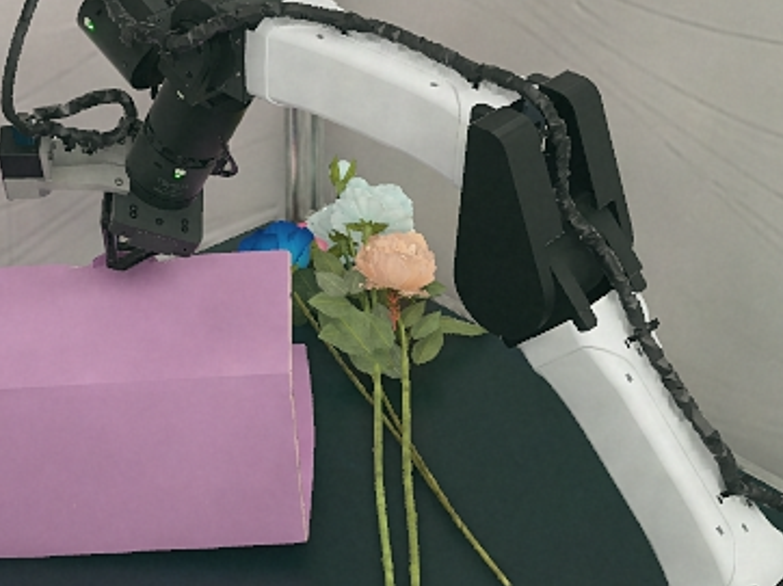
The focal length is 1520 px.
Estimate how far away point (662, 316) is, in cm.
130.0
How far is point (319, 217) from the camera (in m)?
1.437
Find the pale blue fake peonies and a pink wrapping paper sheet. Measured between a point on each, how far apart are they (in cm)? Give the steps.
Pale blue fake peonies: at (386, 212), depth ≈ 137.2 cm
Pink wrapping paper sheet: at (128, 411), depth ≈ 107.4 cm
Offset across the image ≈ 26.5 cm
Depth offset = 137.2 - 107.4 = 29.8 cm
Straight-line distance = √(offset across the image² + depth offset²) = √(26.5² + 29.8²) = 39.9 cm
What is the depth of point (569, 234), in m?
0.849
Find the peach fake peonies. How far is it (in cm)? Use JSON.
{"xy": [366, 338], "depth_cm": 130.4}
